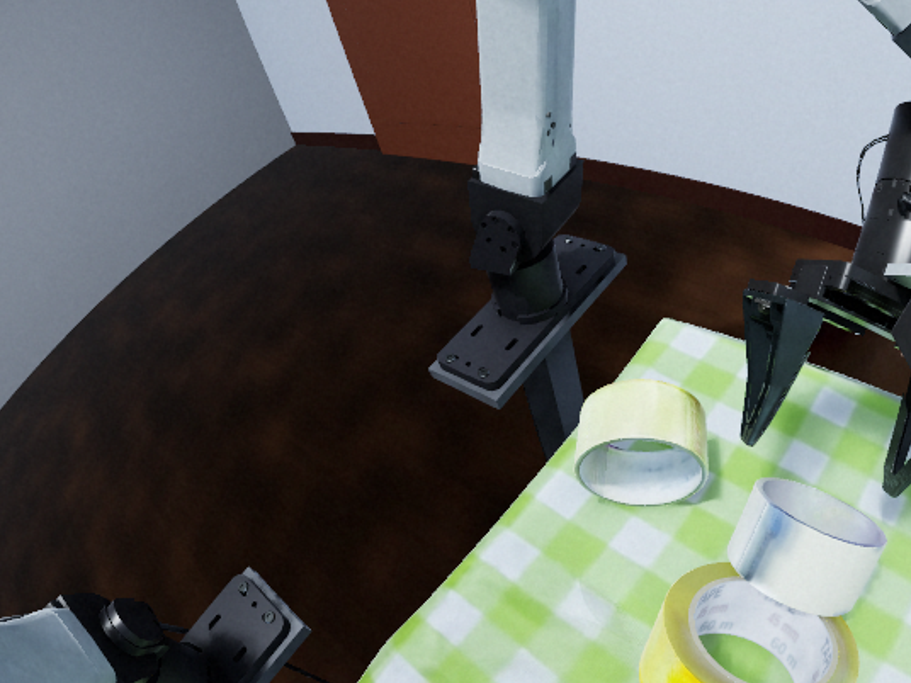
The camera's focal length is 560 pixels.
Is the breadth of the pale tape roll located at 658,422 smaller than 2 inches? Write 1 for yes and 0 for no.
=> 0
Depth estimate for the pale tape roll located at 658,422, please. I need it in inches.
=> About 12.4 inches.
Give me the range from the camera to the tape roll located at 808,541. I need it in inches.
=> About 9.9 inches.
